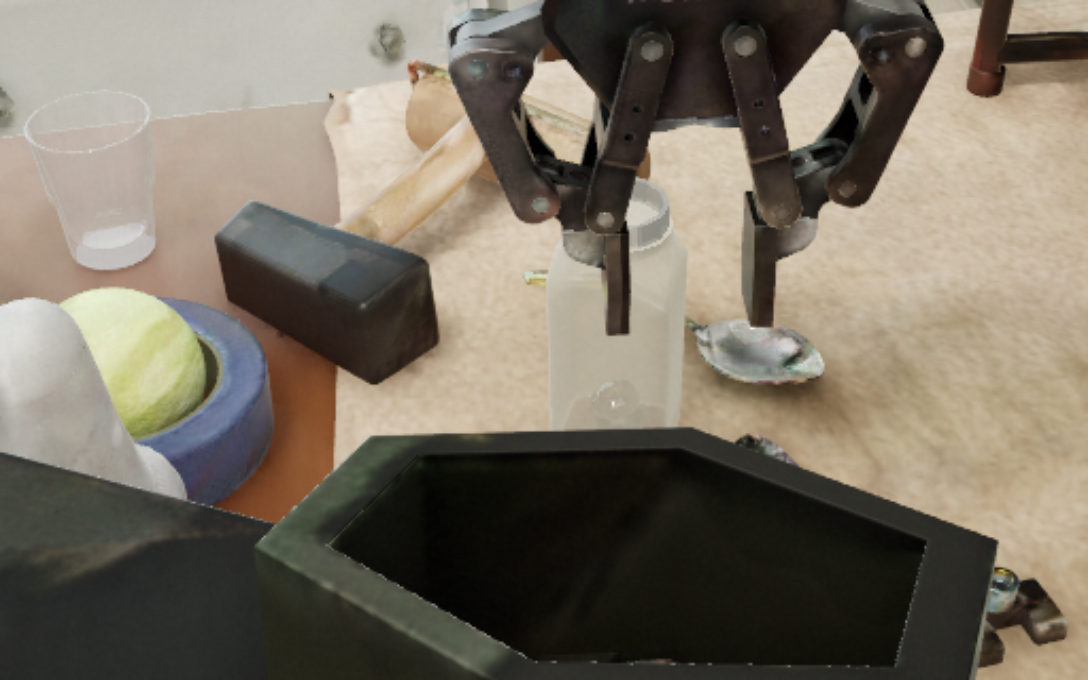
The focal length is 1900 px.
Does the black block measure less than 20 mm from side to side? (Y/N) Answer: N.
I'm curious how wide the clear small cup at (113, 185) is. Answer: 46 mm.
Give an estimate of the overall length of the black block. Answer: 103 mm.
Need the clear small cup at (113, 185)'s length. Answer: 75 mm.
